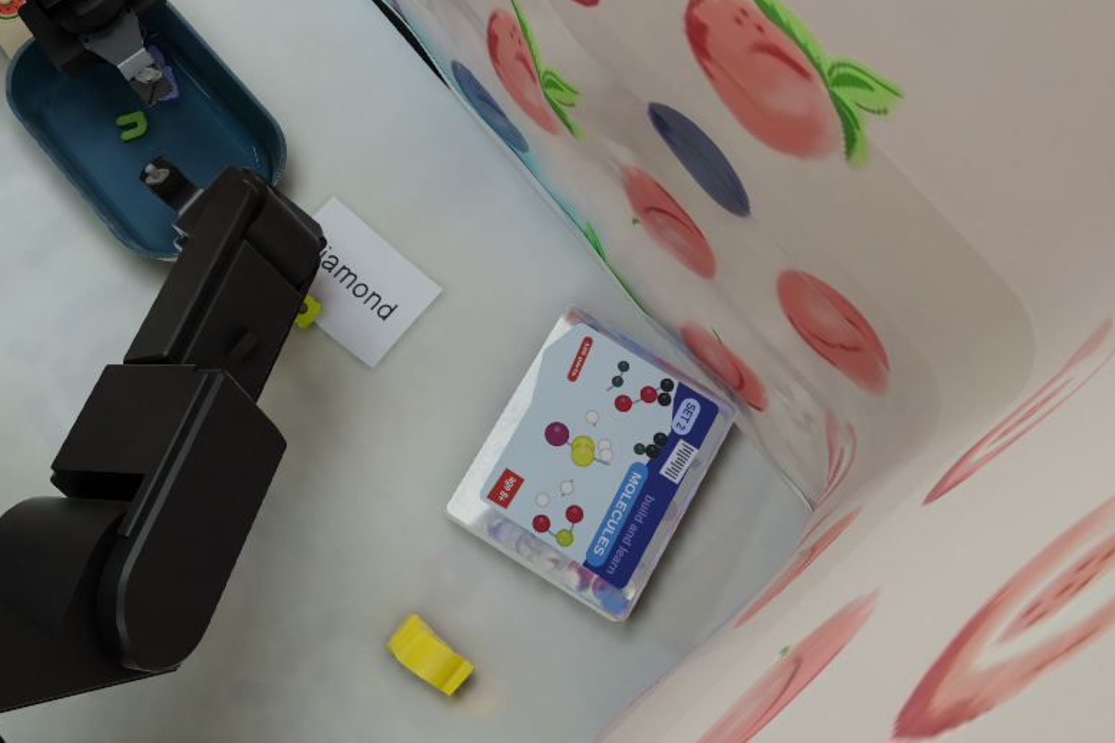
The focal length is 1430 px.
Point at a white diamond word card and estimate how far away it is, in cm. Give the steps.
Pixel: (359, 303)
Endpoints: (317, 324), (386, 243)
Span in the image = √((386 - 317)² + (324 - 243)²) = 106 px
Physical span ≈ 9.0 cm
Depth = focal length · physical span / span in the image = 1430 · 9.0 / 106 = 121.4 cm
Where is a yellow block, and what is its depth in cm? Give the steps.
Pixel: (427, 664)
Endpoints: (397, 628), (459, 685)
Span in the image = √((459 - 397)² + (685 - 628)²) = 84 px
Physical span ≈ 6.4 cm
Depth = focal length · physical span / span in the image = 1430 · 6.4 / 84 = 109.0 cm
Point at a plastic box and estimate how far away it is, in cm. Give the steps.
Pixel: (566, 446)
Endpoints: (532, 570), (660, 357)
Span in the image = √((660 - 532)² + (570 - 357)²) = 249 px
Physical span ≈ 19.5 cm
Depth = focal length · physical span / span in the image = 1430 · 19.5 / 249 = 112.0 cm
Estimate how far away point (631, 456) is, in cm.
111.4
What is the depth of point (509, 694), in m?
1.087
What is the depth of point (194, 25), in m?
1.292
